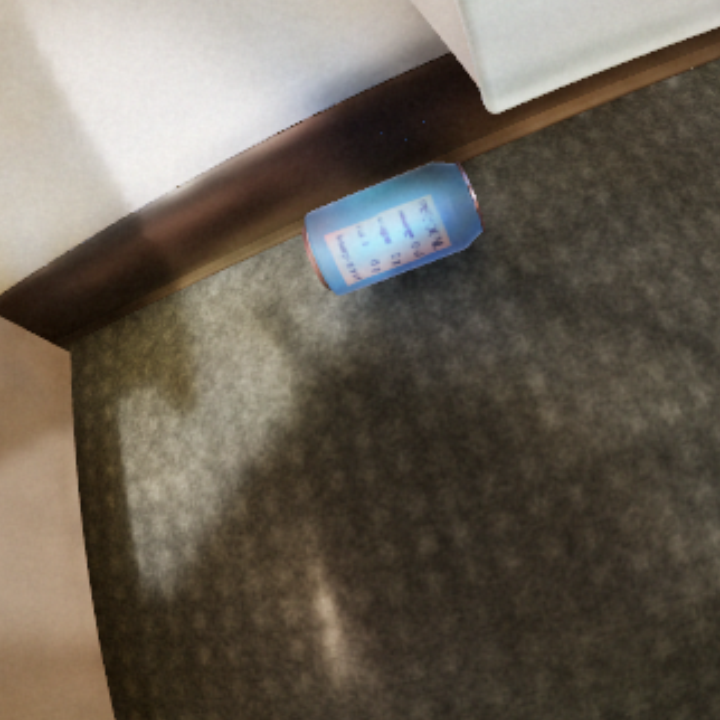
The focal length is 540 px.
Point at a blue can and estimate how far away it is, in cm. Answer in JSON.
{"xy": [410, 220], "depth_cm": 34.5}
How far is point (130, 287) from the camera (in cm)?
48.1
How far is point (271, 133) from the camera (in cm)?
37.0
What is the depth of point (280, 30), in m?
0.301
